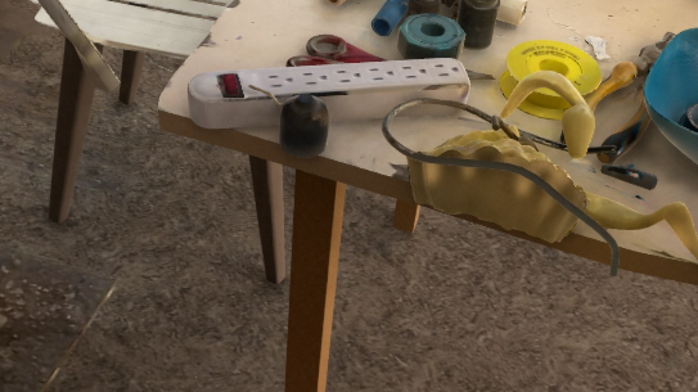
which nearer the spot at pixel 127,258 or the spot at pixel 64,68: spot at pixel 64,68
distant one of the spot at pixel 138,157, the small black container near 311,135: spot at pixel 138,157
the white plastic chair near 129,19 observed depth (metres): 1.4
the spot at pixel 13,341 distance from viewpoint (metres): 1.4
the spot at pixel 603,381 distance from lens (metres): 1.5
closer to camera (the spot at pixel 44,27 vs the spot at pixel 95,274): spot at pixel 95,274
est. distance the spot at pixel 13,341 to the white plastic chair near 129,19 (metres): 0.5
